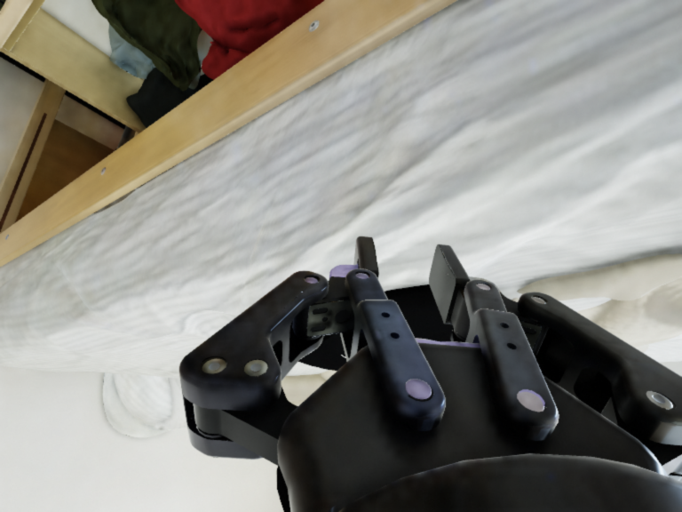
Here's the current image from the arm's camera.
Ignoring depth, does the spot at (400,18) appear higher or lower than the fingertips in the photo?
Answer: The spot at (400,18) is higher in the photo.
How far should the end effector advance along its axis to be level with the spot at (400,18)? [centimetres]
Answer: Looks like 26.3 centimetres.
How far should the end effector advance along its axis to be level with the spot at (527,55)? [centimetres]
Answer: Looks like 15.5 centimetres.
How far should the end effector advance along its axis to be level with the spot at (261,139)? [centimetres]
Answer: Looks like 29.7 centimetres.
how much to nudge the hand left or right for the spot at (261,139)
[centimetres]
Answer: For the spot at (261,139): 13.4 centimetres to the left.
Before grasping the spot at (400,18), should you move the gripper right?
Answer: yes
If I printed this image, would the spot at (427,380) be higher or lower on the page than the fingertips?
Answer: The spot at (427,380) is lower in the image.
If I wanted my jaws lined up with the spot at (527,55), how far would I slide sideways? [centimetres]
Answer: Estimate: 11.0 centimetres to the right.
